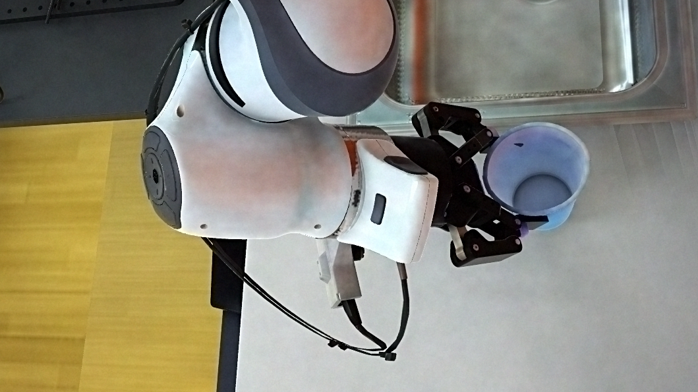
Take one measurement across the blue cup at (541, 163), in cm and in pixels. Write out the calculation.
Actual span ~ 8.5 cm
Opposite edges: (510, 210), (565, 128)
Span in pixels = sqrt((565 - 510)**2 + (210 - 128)**2) = 99 px
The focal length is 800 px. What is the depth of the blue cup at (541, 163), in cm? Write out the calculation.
Distance = focal length * actual span / span in pixels = 800 * 8.5 / 99 = 68.7 cm
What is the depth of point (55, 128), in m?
2.12
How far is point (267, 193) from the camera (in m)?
0.53
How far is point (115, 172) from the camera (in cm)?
202.8
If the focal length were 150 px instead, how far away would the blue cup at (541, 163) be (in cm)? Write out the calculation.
Distance = focal length * actual span / span in pixels = 150 * 8.5 / 99 = 12.9 cm
